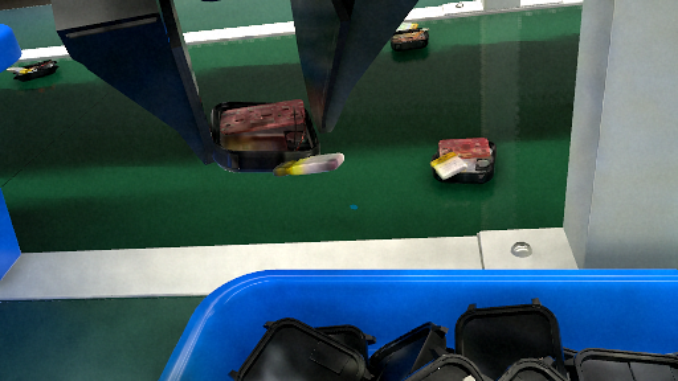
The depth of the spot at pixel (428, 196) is 34 cm.
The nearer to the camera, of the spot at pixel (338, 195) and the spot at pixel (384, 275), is the spot at pixel (384, 275).
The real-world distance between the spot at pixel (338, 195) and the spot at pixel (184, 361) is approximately 17 cm.
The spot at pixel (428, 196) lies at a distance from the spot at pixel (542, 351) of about 15 cm.
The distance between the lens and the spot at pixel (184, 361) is 21 cm.
